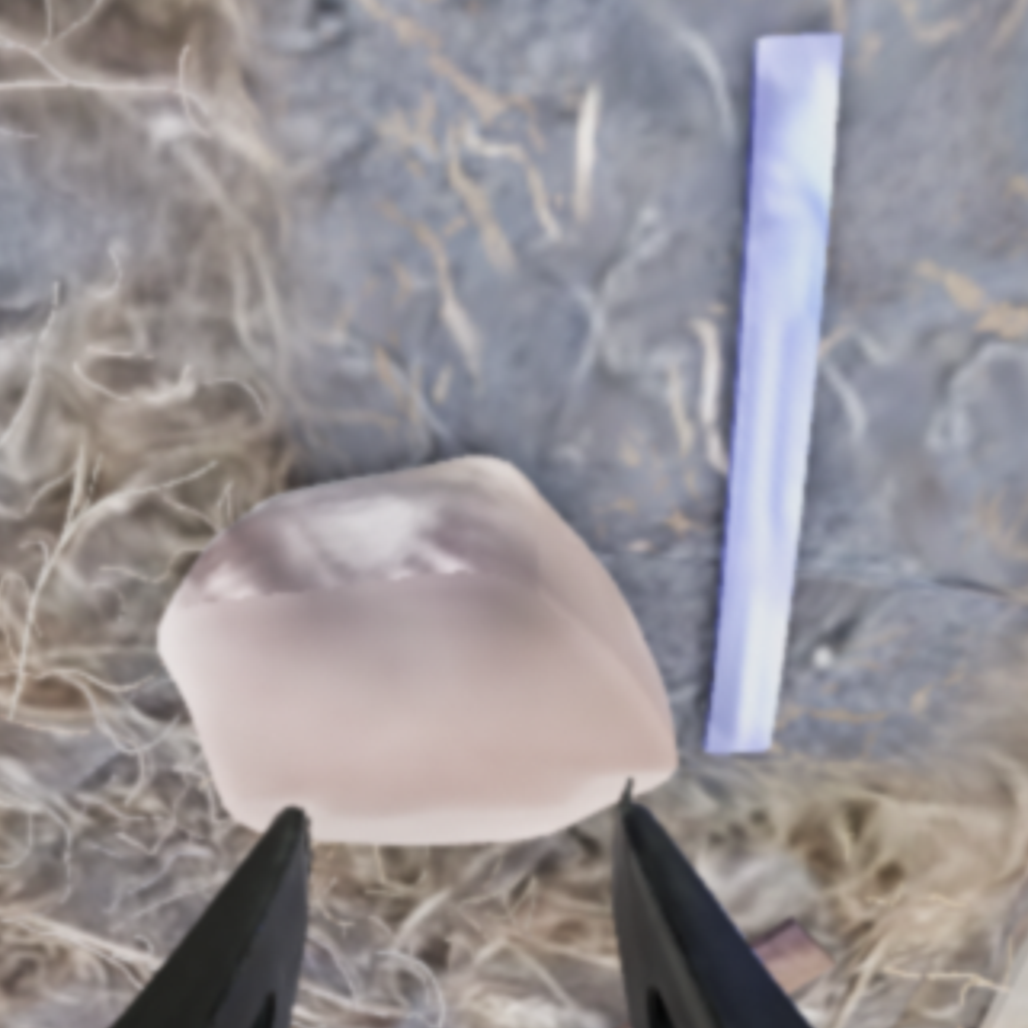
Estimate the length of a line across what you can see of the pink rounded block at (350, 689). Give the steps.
Real span ≈ 14.6 cm
Edges: (201, 752), (614, 580)
Span in pixels = sqrt((614 - 201)^2 + (752 - 580)^2) = 447 px
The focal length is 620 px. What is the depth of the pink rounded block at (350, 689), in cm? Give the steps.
Depth = focal length * real span / span in pixels = 620 * 14.6 / 447 = 20.3 cm
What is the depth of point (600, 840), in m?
0.260
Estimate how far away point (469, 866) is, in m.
0.258
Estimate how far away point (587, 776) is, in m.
0.205
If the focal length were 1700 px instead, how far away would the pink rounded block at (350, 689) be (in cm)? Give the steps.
Depth = focal length * real span / span in pixels = 1700 * 14.6 / 447 = 55.5 cm
